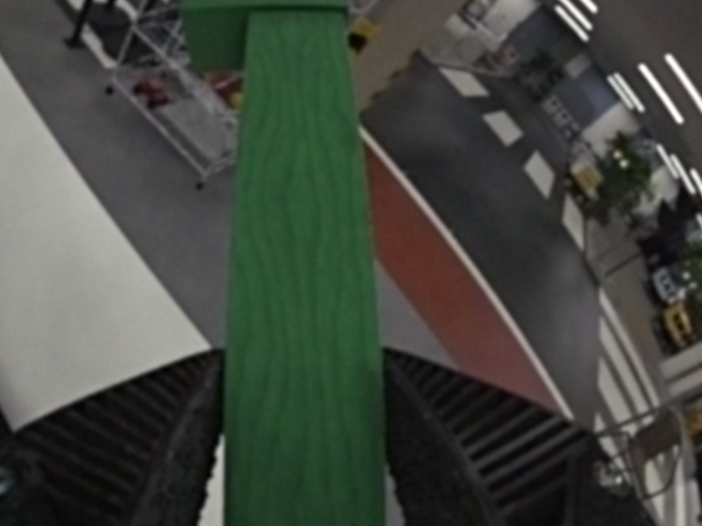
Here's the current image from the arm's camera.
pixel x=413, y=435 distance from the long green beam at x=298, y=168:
6.3 cm
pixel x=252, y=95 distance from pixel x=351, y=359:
7.2 cm
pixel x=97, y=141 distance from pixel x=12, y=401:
149.1 cm
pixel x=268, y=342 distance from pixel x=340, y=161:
4.6 cm
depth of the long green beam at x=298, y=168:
9.9 cm
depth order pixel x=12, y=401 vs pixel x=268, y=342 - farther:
Pixel x=12, y=401
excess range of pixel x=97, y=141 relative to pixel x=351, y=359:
141.0 cm
